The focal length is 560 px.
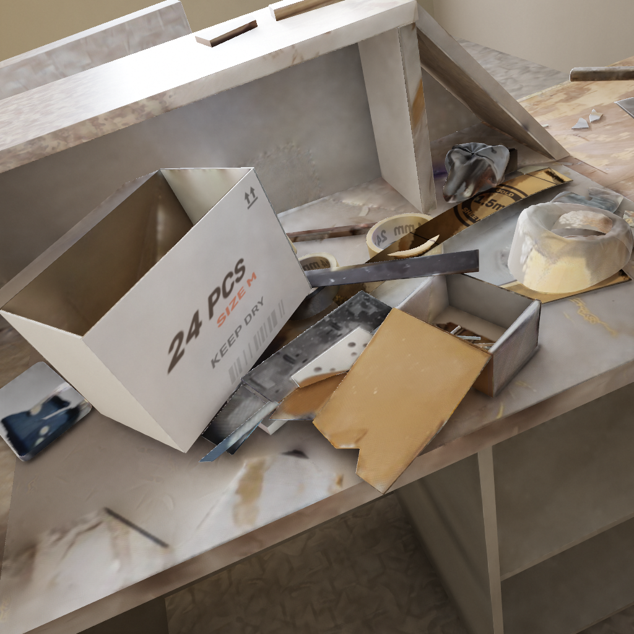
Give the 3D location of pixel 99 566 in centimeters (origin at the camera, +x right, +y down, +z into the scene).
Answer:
(-20.9, 24.0, 53.4)

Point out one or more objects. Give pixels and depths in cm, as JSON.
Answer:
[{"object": "flat rounded rectangle", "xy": [40, 402], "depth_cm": 72.5}, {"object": "translucent whitish ring", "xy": [534, 259], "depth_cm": 66.2}, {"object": "long gold strip", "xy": [467, 214], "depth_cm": 76.3}, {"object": "dark grey metal strip", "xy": [464, 260], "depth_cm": 63.0}, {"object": "grey mottled slab", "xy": [274, 394], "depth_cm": 58.1}, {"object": "white cardboard box", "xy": [200, 290], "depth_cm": 56.0}]

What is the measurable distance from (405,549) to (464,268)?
1.051m

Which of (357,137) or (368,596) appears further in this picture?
(368,596)

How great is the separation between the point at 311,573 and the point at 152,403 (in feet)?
3.596

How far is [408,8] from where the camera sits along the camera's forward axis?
68.0 cm

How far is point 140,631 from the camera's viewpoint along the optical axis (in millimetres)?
1264

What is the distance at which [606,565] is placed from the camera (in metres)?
1.224

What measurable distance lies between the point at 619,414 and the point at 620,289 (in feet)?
1.607

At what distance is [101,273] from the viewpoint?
64.6 centimetres

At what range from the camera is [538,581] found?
4.046ft

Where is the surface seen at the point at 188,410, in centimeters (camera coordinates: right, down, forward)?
(-13.2, 9.6, 57.2)

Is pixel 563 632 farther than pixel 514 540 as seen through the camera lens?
Yes

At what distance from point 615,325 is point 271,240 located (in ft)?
1.279

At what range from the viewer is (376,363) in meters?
0.577

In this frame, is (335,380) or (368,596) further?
(368,596)

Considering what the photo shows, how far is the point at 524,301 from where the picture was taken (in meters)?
0.579

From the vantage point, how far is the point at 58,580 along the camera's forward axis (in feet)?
1.751
